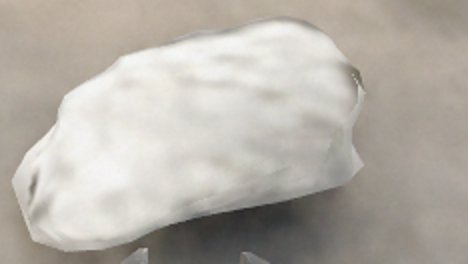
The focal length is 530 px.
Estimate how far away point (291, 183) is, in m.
0.205
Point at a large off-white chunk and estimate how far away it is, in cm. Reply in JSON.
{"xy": [291, 131], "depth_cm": 20.6}
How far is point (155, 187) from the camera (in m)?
0.199
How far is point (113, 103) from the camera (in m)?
0.224
